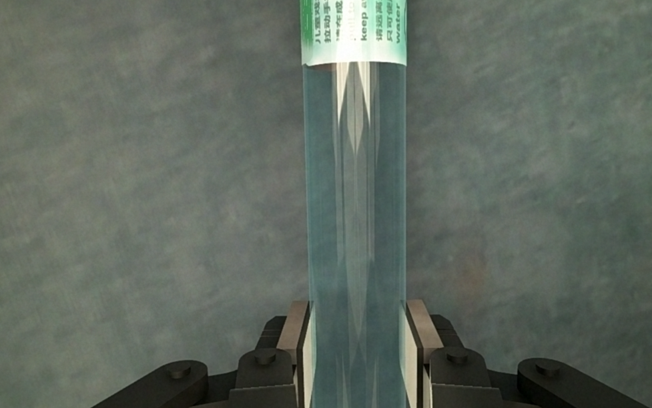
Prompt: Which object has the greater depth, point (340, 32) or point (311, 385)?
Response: point (311, 385)

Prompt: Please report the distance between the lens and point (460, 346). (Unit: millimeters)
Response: 129

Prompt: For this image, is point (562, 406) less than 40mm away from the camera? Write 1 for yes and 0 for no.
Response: 0

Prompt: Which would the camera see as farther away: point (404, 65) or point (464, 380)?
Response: point (404, 65)

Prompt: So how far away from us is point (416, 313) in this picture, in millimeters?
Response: 141

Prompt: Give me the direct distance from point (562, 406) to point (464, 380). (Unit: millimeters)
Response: 18

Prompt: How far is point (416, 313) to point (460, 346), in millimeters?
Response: 16

